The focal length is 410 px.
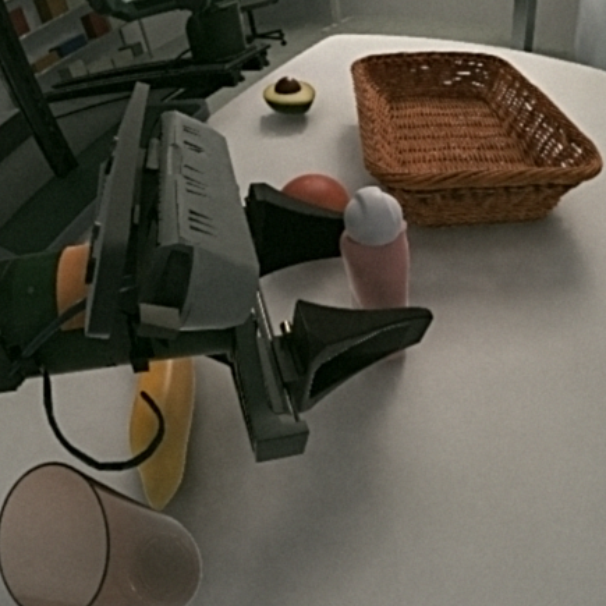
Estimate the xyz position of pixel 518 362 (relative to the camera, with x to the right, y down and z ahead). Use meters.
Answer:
(0.139, 0.039, 0.236)

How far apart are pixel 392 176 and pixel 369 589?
0.26m

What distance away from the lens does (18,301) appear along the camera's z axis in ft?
0.46

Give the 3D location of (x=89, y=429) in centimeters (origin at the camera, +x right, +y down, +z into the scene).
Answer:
(-16.2, 9.2, 26.8)

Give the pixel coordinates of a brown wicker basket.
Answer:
[537, 177]

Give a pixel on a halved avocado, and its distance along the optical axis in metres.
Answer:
(291, 94), 0.478 metres

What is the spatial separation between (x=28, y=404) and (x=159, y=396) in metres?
0.17

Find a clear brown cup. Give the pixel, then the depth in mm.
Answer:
[84, 566], 170 mm

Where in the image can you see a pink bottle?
(371,222)

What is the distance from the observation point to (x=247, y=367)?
14.5 cm

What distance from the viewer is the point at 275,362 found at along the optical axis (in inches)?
6.43

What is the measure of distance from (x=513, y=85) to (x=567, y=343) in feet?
1.02

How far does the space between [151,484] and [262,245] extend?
147 mm

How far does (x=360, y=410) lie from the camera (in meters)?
0.24

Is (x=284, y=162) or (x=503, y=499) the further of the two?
(x=284, y=162)

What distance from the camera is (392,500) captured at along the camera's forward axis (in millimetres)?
203

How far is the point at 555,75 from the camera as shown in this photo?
20.19 inches

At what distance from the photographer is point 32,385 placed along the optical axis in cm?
30.6

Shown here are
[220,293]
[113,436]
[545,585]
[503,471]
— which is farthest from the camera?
[113,436]

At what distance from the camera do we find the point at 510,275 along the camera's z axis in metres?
0.28

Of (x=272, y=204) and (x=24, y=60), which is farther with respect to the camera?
(x=24, y=60)
